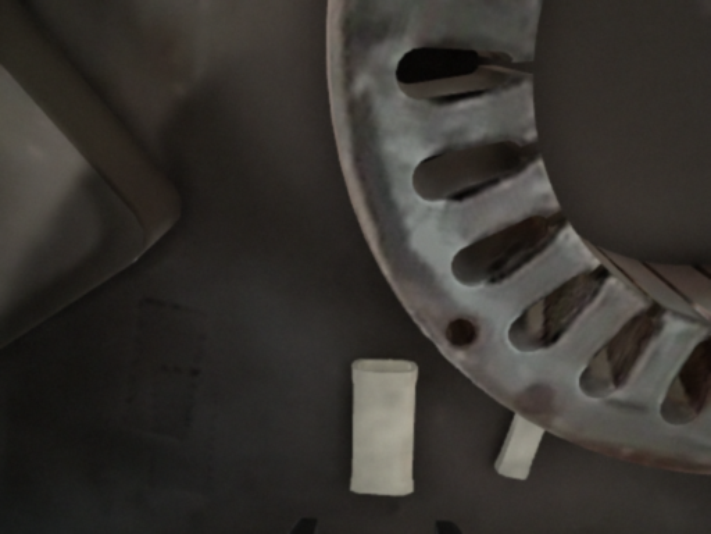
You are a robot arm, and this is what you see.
- I'd like the distance from the camera to the white sleeve located at <377, 452>. Use cm. No need to be exact.
- 13 centimeters
- Which sits in front relative to the camera, the point at <374, 465> or the grey slotted metal ring located at <507, 287>?
- The grey slotted metal ring located at <507, 287>
- Estimate how far from the lens the point at <167, 198> is. Use cm. No need to be exact.
- 11 centimeters
